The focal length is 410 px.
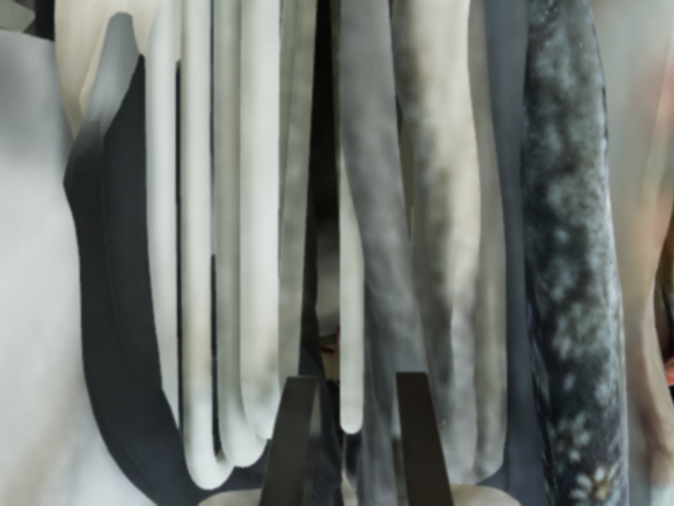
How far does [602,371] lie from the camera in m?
0.086

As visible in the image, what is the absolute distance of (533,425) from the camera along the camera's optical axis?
0.330 feet

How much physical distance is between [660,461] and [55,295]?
0.174 meters

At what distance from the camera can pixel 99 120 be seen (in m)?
0.098

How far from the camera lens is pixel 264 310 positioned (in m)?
0.106

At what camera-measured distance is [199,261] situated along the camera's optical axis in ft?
0.358

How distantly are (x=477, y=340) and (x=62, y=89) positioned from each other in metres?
0.126

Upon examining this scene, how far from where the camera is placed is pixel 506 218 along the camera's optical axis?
109 mm

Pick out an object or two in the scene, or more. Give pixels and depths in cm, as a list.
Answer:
- slate blue shirt [522, 457]: 10.6 cm
- empty white hanger [349, 335]: 12.4 cm

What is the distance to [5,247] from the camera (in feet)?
0.258

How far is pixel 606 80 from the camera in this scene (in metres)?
0.146

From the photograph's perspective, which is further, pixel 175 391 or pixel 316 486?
pixel 316 486

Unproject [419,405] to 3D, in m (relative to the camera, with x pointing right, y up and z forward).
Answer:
(0.017, -0.031, 0.083)

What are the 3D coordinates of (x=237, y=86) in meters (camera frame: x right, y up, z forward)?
(-0.027, 0.044, 0.111)

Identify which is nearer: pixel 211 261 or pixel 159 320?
pixel 159 320

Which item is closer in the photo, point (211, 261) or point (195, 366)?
point (195, 366)

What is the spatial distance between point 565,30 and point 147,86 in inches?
4.06

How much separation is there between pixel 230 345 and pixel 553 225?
0.087 meters
